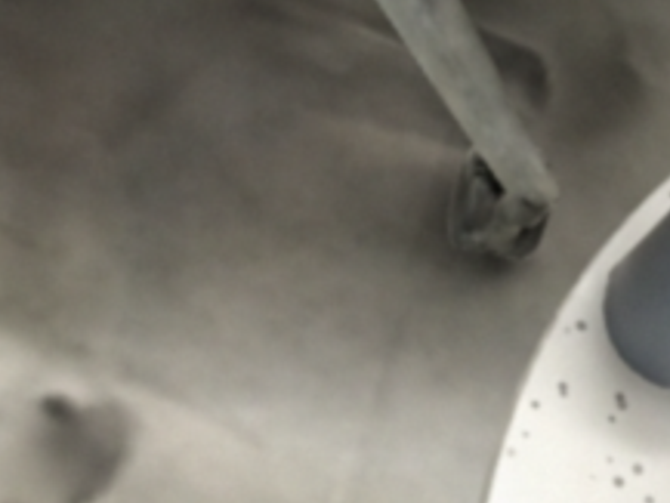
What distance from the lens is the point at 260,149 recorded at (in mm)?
1175

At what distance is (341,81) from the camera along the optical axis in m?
1.21

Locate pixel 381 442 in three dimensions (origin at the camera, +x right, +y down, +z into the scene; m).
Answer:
(0.026, 0.109, 1.118)

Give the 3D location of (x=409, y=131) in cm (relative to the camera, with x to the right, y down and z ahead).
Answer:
(4.5, -7.4, 120.5)

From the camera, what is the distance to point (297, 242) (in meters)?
1.16

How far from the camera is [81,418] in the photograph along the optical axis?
108.3 centimetres

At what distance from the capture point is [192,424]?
3.596ft

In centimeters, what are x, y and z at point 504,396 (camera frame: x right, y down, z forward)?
(9.9, 8.5, 114.9)

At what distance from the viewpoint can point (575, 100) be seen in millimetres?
1245

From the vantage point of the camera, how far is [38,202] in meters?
1.13

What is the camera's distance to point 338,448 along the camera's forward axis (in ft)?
3.64

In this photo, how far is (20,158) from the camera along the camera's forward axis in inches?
44.69
